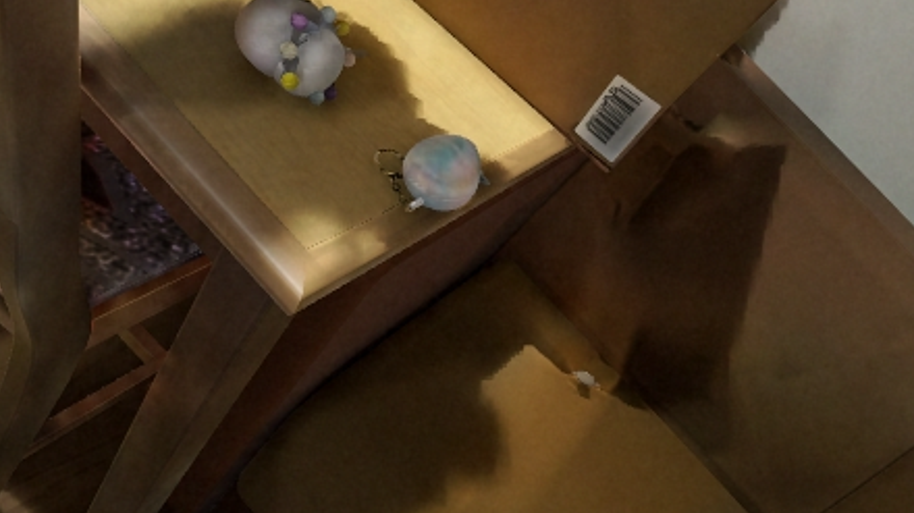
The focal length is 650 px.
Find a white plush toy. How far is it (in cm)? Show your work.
Location: (283, 40)
Endpoints: (269, 76), (325, 6)
Apparent span = sqrt((325 - 269)^2 + (76 - 6)^2) = 90 px
True span ≈ 6.0 cm
Distance = focal length * true span / apparent span = 650 * 6.0 / 90 = 43.3 cm
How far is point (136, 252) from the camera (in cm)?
63.9
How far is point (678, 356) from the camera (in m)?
0.980
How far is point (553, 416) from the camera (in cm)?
83.9
